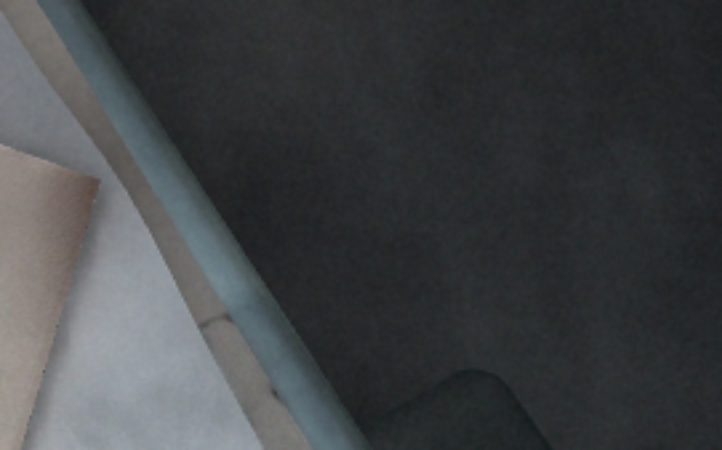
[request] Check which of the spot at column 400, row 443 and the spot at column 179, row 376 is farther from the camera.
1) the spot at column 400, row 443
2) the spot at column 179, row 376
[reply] 1)
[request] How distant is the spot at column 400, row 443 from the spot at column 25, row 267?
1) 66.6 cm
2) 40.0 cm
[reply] 1)
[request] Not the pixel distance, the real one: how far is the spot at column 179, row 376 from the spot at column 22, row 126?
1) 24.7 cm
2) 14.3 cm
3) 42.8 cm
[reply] 2)
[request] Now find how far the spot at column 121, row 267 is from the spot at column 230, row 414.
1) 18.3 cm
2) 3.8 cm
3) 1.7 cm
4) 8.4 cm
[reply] 4)
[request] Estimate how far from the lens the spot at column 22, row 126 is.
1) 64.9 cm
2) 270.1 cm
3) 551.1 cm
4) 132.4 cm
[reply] 1)
